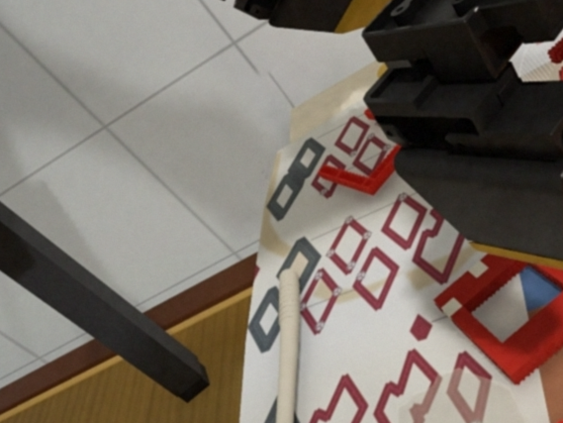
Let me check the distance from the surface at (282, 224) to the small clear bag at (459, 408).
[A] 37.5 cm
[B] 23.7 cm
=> [B]
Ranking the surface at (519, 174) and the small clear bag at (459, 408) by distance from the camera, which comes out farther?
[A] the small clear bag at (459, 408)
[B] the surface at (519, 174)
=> [A]
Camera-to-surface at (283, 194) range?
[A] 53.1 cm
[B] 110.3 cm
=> [A]
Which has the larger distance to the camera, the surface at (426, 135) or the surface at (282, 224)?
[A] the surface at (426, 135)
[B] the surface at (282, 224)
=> [B]
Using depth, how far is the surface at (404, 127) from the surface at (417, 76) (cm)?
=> 1.5 cm
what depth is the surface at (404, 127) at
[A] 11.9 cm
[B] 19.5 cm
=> [B]
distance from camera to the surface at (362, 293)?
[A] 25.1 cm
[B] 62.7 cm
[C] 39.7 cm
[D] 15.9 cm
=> [C]
